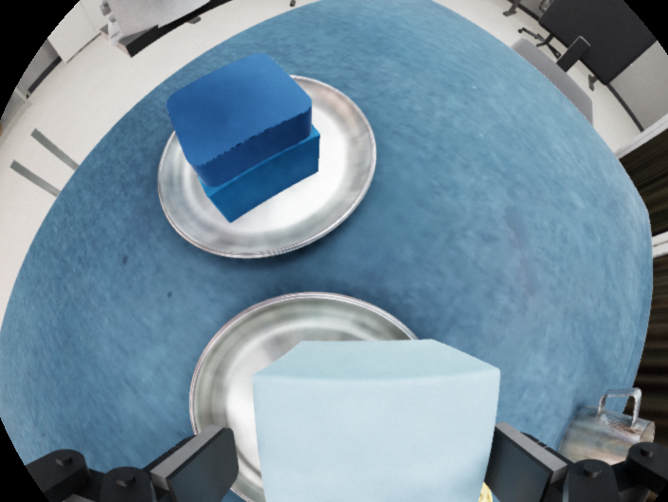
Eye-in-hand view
From the fingertips, the nearer of point [578, 129] and point [480, 294] is point [480, 294].
I need to move sideways to line up with point [142, 169], and the move is 15 centimeters to the left.
The along-axis distance from the fingertips to point [142, 169] works out to 4 centimeters.
